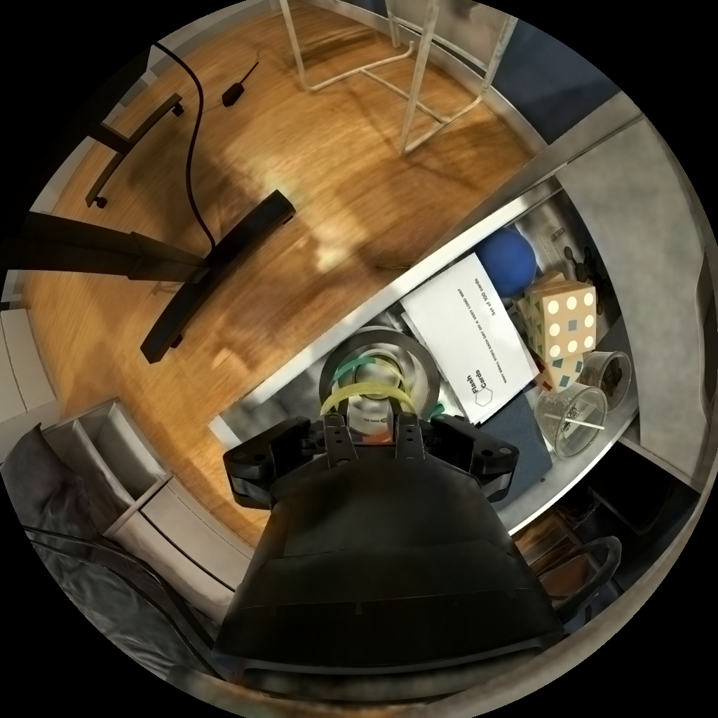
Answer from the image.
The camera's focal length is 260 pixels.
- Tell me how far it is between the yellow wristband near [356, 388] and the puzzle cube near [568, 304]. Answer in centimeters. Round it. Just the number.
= 17
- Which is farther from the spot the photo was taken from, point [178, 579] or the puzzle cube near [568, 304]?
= point [178, 579]
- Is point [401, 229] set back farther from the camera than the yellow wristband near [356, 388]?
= Yes.
